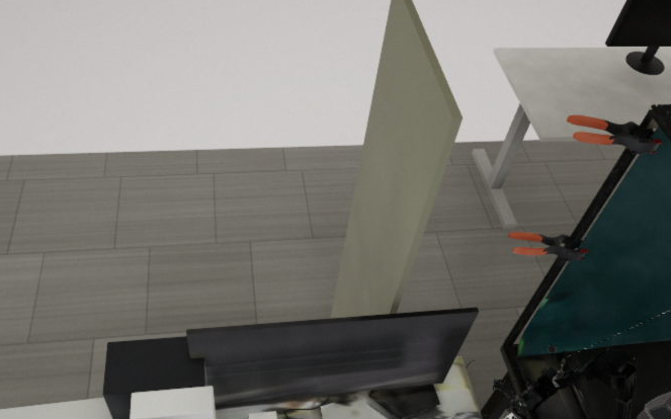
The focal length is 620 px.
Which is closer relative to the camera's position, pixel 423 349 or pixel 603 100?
pixel 423 349

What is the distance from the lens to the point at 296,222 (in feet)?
10.837

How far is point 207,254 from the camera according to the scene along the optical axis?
3101 mm

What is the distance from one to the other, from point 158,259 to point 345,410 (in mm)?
1524

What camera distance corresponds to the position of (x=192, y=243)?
3136 mm

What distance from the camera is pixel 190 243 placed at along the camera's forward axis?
313.5 centimetres

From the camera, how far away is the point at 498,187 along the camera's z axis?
3.577 metres

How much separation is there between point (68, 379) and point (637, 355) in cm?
221.4

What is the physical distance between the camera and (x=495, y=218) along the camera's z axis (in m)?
3.479

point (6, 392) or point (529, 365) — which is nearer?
point (529, 365)

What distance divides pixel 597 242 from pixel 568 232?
6.264 ft

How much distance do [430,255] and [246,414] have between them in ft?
5.390

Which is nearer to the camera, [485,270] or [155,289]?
[155,289]

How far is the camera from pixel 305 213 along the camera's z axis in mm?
3352

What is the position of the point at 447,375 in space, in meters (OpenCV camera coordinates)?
(0.361, 0.537, 2.003)

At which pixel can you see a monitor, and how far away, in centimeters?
[248,365], 168.3 centimeters

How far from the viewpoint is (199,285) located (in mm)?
2973

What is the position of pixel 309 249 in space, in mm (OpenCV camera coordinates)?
(-136, 206, 3191)
